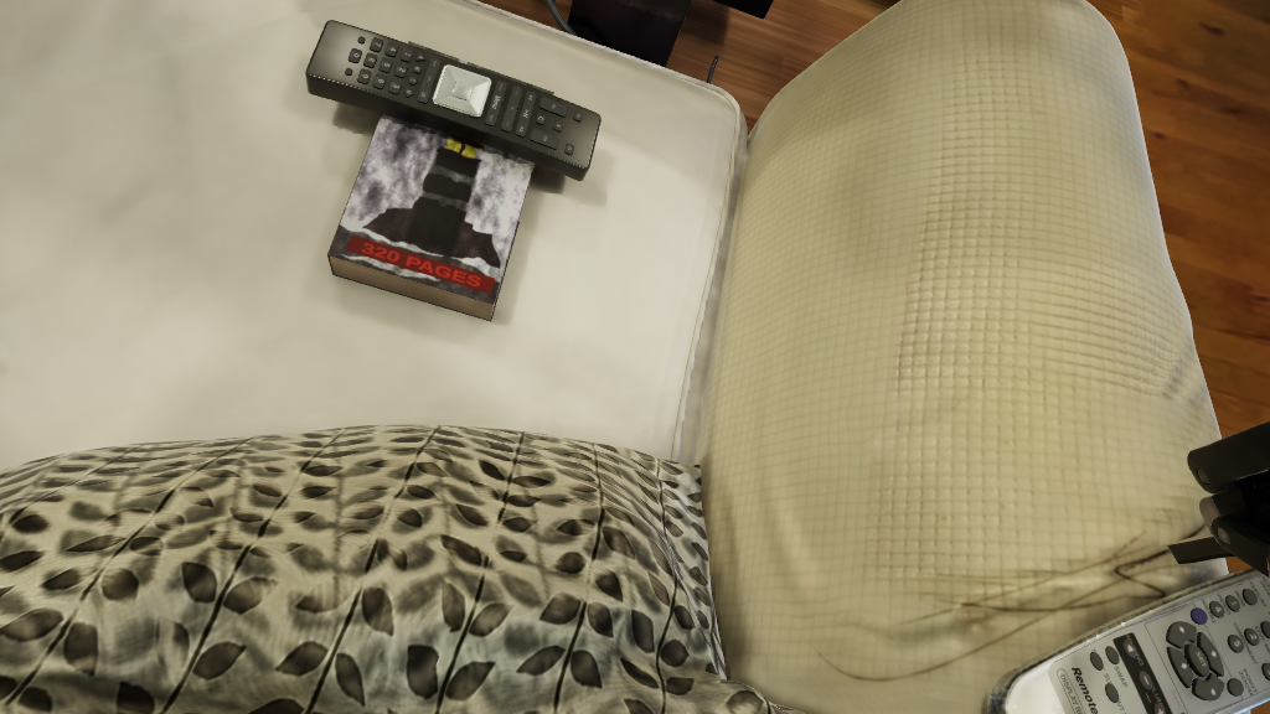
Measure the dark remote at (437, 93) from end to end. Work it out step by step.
Actual size ~ 18.7 cm
Edges: (312, 53), (595, 145)
Apparent size = sqrt((595 - 312)**2 + (145 - 53)**2) = 298 px
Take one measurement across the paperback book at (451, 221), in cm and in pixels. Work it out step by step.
Actual size ~ 10.6 cm
Edges: (351, 192), (514, 240)
Apparent size = sqrt((514 - 351)**2 + (240 - 192)**2) = 170 px
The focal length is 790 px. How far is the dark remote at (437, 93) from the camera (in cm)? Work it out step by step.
Depth = focal length * actual size / apparent size = 790 * 18.7 / 298 = 49.6 cm
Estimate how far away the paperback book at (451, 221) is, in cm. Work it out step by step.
Depth = focal length * actual size / apparent size = 790 * 10.6 / 170 = 49.3 cm
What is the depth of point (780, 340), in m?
0.504
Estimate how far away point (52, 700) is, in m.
0.268
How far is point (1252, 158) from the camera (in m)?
1.670
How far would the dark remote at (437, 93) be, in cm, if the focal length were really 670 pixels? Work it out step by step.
Depth = focal length * actual size / apparent size = 670 * 18.7 / 298 = 42.0 cm
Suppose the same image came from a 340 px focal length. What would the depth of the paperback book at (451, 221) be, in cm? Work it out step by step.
Depth = focal length * actual size / apparent size = 340 * 10.6 / 170 = 21.2 cm
